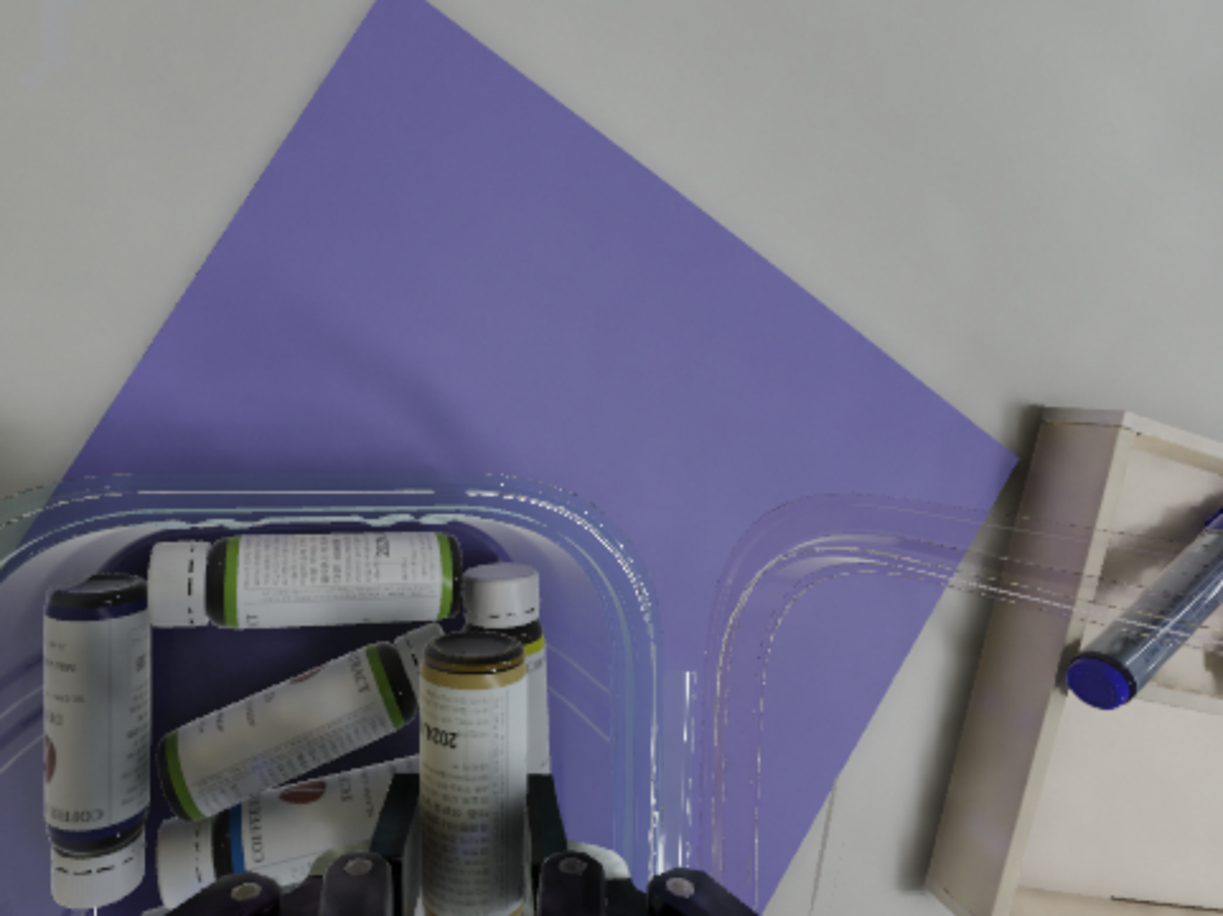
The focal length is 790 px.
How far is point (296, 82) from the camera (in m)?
0.217
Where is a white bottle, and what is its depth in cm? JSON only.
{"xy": [456, 726], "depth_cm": 16.7}
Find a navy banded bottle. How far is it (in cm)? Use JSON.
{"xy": [115, 749], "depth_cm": 19.1}
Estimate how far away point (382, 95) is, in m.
0.220
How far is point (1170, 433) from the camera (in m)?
0.263
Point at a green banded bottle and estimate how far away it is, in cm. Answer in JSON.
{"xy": [308, 731], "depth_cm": 20.0}
